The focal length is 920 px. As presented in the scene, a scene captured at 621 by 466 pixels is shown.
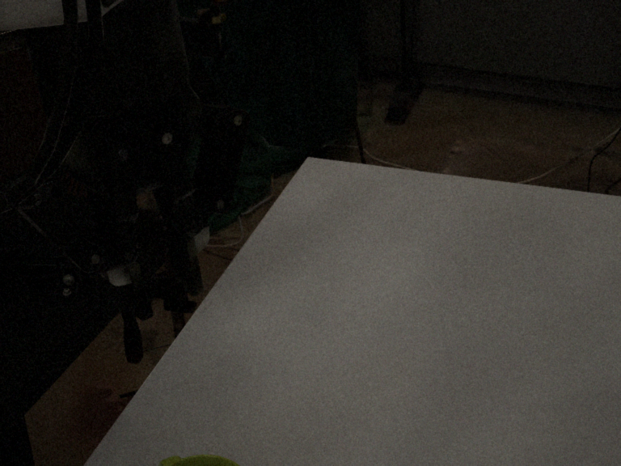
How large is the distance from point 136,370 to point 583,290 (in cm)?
128.7

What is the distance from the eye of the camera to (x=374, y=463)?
90.7 cm

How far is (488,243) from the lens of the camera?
1.272 meters

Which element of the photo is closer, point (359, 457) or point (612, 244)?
point (359, 457)

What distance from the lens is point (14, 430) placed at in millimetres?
1055

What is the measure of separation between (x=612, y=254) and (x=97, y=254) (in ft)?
3.056

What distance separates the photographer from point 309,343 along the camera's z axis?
3.533ft

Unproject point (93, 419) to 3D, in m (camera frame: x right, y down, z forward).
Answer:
(-0.480, 0.412, 2.027)

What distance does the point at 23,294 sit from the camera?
41.72 inches

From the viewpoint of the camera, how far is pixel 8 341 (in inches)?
38.64

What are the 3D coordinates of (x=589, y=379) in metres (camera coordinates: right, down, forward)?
(0.309, 0.163, 1.015)

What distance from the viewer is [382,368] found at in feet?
3.396

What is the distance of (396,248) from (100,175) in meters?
0.834

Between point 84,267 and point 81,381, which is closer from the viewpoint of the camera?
point 84,267

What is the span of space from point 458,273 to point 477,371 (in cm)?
20.4

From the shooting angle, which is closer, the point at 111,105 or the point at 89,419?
the point at 111,105

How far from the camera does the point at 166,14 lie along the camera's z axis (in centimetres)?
42.9

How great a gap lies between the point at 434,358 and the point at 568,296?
222 millimetres

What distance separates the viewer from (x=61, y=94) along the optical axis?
0.307 meters

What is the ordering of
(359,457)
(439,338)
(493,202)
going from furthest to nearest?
1. (493,202)
2. (439,338)
3. (359,457)

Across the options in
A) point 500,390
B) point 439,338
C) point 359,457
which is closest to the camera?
point 359,457

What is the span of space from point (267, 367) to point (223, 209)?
553 mm

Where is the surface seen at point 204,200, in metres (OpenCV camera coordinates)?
(-0.059, -0.018, 0.508)
